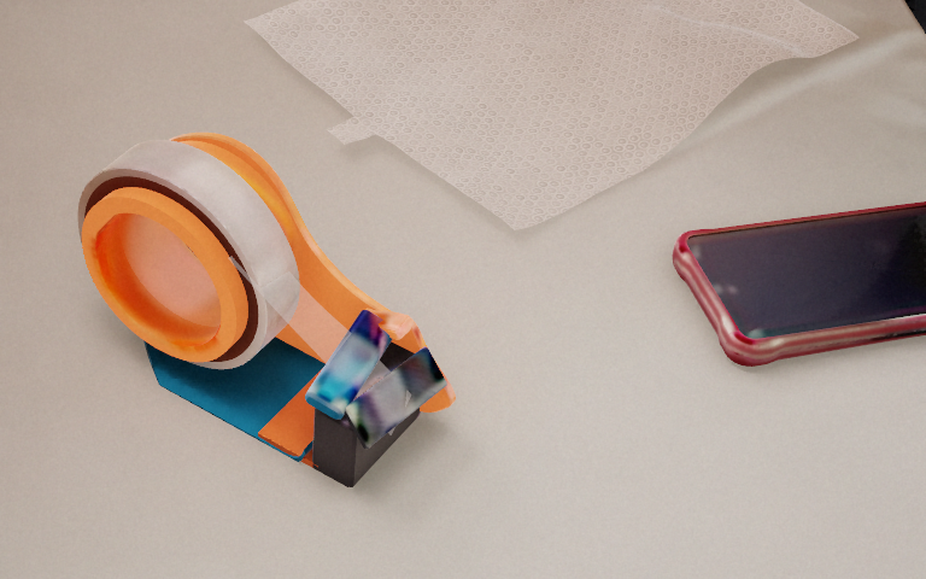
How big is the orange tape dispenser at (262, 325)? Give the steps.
Actual span ≈ 15.5 cm
Endpoints: (111, 162), (382, 455)
Span in pixels = √((382 - 111)² + (455 - 162)²) = 399 px
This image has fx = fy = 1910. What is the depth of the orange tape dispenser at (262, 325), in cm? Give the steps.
Depth = focal length · actual span / span in pixels = 1910 · 15.5 / 399 = 74.2 cm
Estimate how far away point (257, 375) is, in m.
0.79
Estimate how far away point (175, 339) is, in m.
0.77
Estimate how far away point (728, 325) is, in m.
0.82
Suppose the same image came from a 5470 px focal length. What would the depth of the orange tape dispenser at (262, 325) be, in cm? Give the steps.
Depth = focal length · actual span / span in pixels = 5470 · 15.5 / 399 = 212.5 cm
